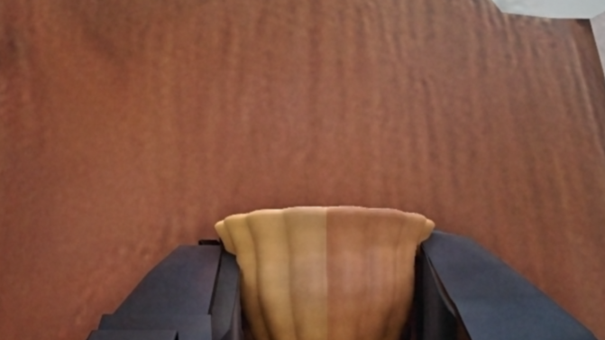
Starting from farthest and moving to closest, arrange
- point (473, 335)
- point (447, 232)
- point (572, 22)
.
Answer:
point (572, 22), point (447, 232), point (473, 335)

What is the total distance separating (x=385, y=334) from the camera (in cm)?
9.9

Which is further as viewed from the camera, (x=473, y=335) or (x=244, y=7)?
(x=244, y=7)

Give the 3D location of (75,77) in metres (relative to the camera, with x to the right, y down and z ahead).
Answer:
(-0.058, -0.024, 0.162)

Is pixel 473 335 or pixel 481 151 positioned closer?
pixel 473 335

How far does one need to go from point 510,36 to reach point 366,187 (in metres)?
0.054

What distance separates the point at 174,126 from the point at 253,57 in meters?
0.027

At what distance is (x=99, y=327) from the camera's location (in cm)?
8.2

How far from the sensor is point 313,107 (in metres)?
0.152

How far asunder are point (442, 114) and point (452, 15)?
2.9 cm

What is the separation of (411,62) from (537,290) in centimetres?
8.1

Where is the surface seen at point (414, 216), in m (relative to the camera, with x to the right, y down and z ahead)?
(0.018, 0.007, 0.101)

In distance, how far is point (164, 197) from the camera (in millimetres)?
145

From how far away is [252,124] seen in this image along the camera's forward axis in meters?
0.152

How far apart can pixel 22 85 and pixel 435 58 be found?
0.104 metres

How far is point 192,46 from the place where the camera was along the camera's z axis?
6.42 inches

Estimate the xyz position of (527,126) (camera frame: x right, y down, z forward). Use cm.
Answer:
(5.2, -1.0, 14.5)

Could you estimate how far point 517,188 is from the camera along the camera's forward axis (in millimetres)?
139

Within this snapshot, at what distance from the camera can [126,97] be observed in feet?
0.518

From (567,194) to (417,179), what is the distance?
3.2 cm

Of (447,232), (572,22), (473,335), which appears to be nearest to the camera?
(473,335)

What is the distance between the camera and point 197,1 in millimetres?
169

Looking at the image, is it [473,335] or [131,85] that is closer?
[473,335]
